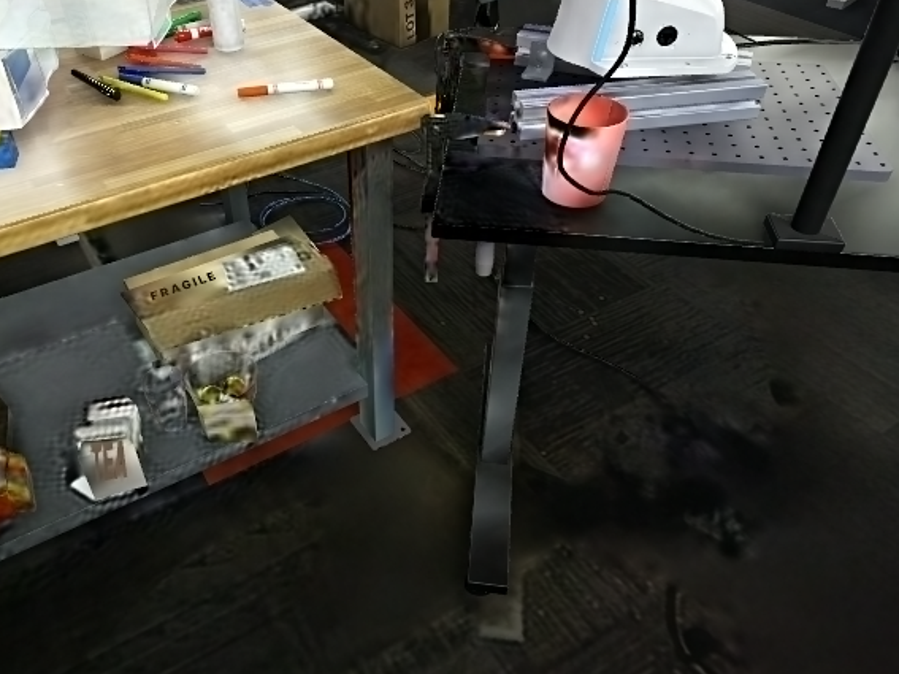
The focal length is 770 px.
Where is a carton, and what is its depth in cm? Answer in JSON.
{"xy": [187, 313], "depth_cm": 148.8}
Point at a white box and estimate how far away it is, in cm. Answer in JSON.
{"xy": [105, 454], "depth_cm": 125.3}
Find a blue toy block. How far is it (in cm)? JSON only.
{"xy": [3, 156], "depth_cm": 95.9}
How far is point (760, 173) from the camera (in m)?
0.876
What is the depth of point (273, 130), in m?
1.029
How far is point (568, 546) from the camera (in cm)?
140.1
